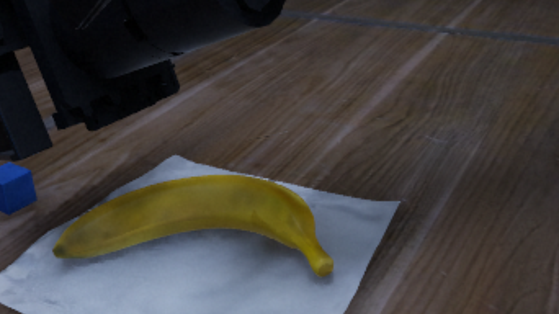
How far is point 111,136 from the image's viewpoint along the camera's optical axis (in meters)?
0.60

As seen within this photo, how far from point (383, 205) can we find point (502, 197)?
3.50 inches

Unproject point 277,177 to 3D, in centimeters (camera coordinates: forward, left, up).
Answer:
(52.4, 0.2, -1.6)

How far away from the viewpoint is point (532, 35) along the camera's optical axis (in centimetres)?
84.3

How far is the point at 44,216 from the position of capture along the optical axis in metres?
0.47

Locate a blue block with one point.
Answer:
(2, 187)

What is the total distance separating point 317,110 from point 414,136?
100 mm

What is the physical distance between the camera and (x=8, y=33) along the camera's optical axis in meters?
0.33

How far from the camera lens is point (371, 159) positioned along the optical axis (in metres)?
0.55

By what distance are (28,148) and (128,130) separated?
0.898ft

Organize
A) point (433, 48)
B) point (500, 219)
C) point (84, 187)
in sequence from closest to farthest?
point (500, 219) → point (84, 187) → point (433, 48)

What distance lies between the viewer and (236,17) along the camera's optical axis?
27.8 centimetres

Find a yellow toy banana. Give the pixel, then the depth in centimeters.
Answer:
[134, 208], 42.2 centimeters

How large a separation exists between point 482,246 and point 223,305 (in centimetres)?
17.3

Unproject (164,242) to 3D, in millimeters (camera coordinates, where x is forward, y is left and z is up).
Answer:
(441, 76, -56)

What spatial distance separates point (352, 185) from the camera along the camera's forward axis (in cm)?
51.1

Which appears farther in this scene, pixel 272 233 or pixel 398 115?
pixel 398 115

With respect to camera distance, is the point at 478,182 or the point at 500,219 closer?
the point at 500,219

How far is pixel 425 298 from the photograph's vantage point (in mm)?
391
